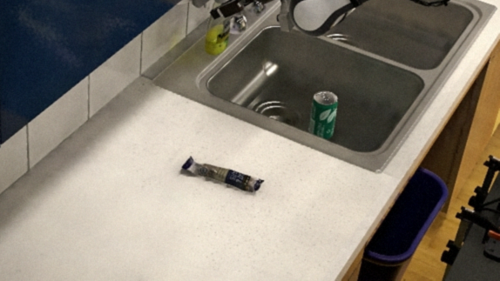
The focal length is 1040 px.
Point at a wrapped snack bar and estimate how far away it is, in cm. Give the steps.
Position in the image: (252, 183)
Edges: (184, 162), (260, 187)
Size in pixels = sqrt((260 - 184)**2 + (187 - 162)**2) = 80 px
Actual size ~ 15.9 cm
Depth = focal length * actual size / size in pixels = 1040 * 15.9 / 80 = 206.7 cm
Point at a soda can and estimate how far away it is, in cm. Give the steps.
Position in the image: (324, 128)
Edges: (311, 112), (335, 116)
Size in pixels = sqrt((335 - 311)**2 + (116 - 112)**2) = 24 px
Actual size ~ 5.5 cm
Depth = focal length * actual size / size in pixels = 1040 * 5.5 / 24 = 238.3 cm
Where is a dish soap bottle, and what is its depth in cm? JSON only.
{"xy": [217, 44], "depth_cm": 236.4}
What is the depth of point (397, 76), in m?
2.48
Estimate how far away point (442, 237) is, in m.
3.26
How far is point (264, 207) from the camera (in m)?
2.01
